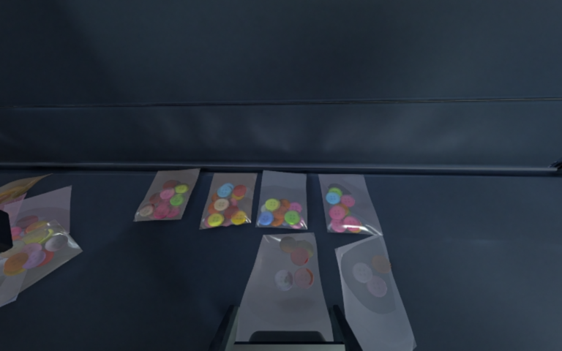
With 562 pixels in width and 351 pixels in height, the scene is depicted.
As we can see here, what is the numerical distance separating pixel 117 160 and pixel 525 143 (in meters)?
0.464

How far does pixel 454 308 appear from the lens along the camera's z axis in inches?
5.73

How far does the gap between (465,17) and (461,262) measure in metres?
0.182

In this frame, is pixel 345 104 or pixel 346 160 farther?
pixel 346 160

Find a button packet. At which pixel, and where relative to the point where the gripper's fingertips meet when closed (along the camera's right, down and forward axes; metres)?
[229,204], offset (-0.054, -0.070, 0.065)

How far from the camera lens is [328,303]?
151 mm

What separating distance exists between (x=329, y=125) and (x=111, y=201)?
0.250 m

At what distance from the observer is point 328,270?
0.165 m

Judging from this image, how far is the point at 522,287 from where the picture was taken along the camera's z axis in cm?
15.2

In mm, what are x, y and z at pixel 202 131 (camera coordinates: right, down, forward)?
(-84, -47, 214)

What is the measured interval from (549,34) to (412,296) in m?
0.208

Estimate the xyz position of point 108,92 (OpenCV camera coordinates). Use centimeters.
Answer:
(-16.1, -7.8, 18.7)

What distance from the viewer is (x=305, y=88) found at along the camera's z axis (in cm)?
17.5

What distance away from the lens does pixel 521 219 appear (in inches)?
7.40

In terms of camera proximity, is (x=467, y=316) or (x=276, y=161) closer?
(x=467, y=316)

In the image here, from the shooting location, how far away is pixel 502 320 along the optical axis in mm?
140

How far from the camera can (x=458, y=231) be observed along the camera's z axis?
0.183m

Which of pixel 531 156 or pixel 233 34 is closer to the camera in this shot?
pixel 233 34
